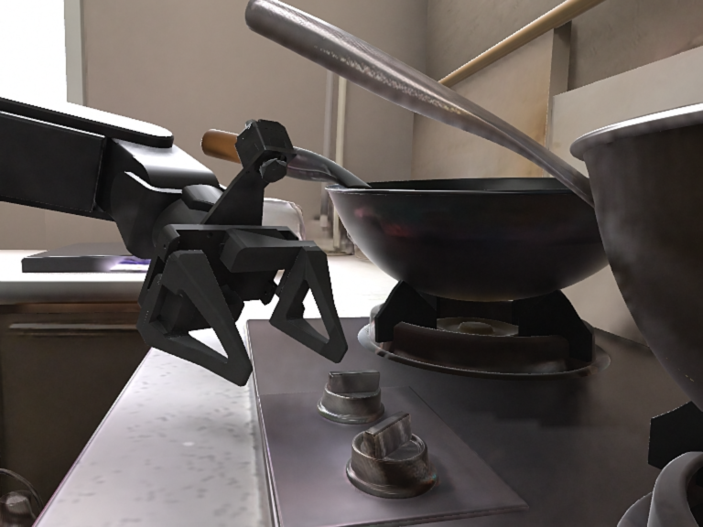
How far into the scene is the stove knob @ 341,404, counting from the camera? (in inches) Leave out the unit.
13.5
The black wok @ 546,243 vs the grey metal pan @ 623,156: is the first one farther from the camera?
Yes.
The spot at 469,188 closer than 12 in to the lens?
No.
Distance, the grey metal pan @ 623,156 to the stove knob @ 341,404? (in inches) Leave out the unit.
9.4
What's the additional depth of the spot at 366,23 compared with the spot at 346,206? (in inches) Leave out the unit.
42.2
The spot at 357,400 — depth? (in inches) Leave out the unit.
13.4
